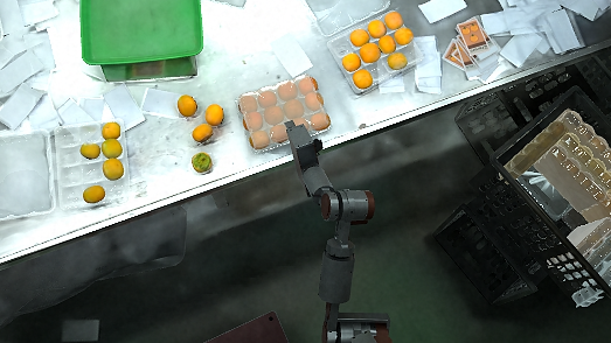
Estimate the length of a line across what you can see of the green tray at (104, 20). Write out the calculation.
Physical span ≈ 29.6 cm
Opposite edges: (80, 26), (201, 15)
Span in the image = √((201 − 80)² + (26 − 15)²) = 121 px
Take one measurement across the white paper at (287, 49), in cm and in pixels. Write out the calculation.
Physical span ≈ 11.7 cm
Opposite edges: (279, 37), (302, 72)
Span in the image = √((302 − 279)² + (72 − 37)²) = 42 px
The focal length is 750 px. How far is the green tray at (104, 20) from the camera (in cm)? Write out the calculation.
Depth = focal length × physical span / span in the image = 750 × 29.6 / 121 = 183.5 cm
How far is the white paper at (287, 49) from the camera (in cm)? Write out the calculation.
Depth = focal length × physical span / span in the image = 750 × 11.7 / 42 = 208.9 cm
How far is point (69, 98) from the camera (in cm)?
189.0
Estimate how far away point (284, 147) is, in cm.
189.6
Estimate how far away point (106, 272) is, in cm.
217.1
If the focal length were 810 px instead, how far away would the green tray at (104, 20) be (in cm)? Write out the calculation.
Depth = focal length × physical span / span in the image = 810 × 29.6 / 121 = 198.1 cm
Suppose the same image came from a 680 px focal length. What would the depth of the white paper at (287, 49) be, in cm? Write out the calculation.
Depth = focal length × physical span / span in the image = 680 × 11.7 / 42 = 189.4 cm
